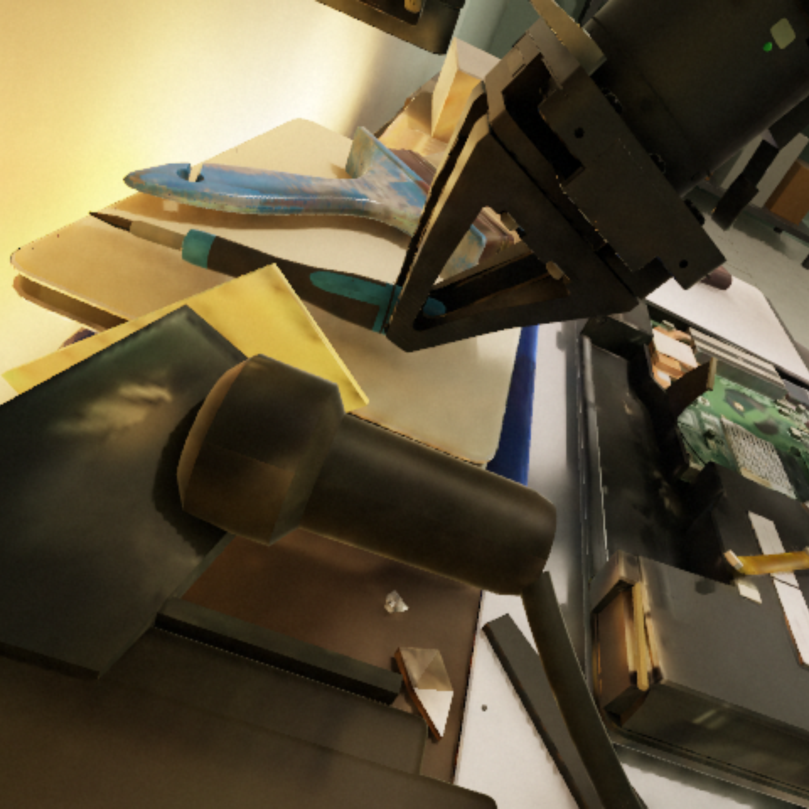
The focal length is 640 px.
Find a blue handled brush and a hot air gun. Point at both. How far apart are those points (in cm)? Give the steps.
Blue handled brush: at (388, 189), depth ≈ 31.0 cm
Hot air gun: at (275, 427), depth ≈ 9.2 cm
Difference in the image plane ≈ 10.9 cm
Depth difference = 31.0 - 9.2 = 21.8 cm
Straight-line distance = √(difference in the image plane² + depth difference²) = √(10.9² + 21.8²) = 24.4 cm
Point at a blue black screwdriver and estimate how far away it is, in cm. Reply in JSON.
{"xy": [354, 299], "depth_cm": 21.9}
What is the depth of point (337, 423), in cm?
10.0
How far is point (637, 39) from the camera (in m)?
0.166
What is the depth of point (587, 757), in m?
0.103
